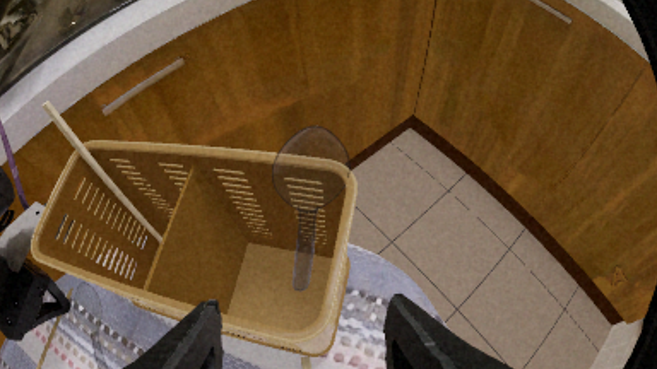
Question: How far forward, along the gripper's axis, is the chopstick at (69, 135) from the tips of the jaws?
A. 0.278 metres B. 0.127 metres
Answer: B

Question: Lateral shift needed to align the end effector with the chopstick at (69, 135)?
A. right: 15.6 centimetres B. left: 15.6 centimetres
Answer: B

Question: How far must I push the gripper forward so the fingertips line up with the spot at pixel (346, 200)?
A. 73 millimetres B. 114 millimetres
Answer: A

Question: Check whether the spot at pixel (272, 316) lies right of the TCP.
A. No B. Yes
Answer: A

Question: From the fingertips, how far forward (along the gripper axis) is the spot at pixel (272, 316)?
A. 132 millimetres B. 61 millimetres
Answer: A

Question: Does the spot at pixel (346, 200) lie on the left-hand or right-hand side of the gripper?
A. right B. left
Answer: A

